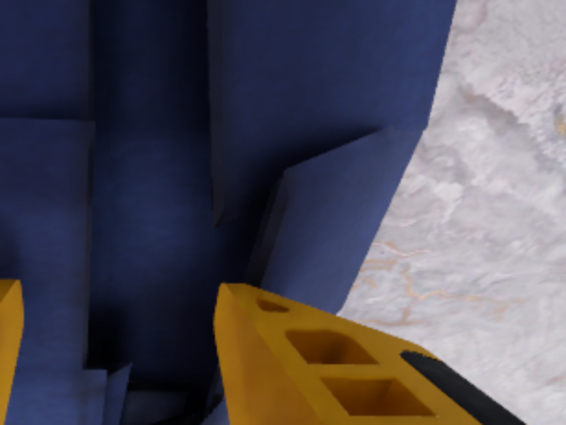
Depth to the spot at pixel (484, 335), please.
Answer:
9.7 inches
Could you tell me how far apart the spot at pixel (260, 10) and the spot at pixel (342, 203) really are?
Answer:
2.1 inches
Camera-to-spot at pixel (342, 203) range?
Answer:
4.6 inches
